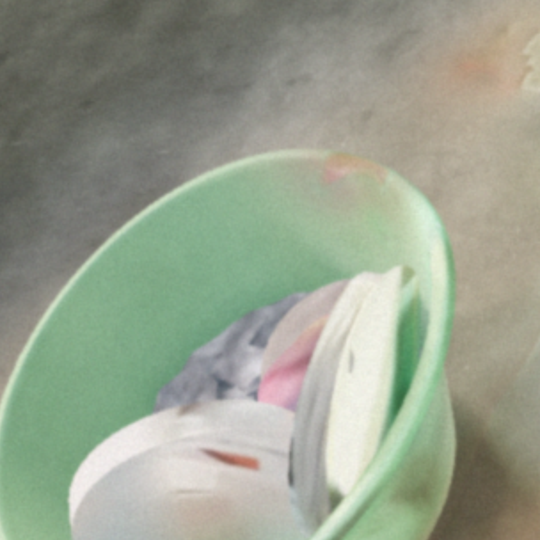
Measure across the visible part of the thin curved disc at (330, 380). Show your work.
Real size ~ 17.8 cm
Opposite edges: (298, 527), (354, 277)
Size in pixels = sqrt((354 - 298)**2 + (527 - 277)**2) = 256 px
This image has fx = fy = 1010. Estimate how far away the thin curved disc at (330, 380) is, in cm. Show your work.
Distance = focal length * real size / size in pixels = 1010 * 17.8 / 256 = 70.2 cm
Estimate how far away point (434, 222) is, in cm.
73.9
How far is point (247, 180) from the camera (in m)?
0.914
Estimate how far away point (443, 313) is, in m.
0.694
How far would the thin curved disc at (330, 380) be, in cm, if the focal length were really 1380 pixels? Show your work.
Distance = focal length * real size / size in pixels = 1380 * 17.8 / 256 = 96.0 cm
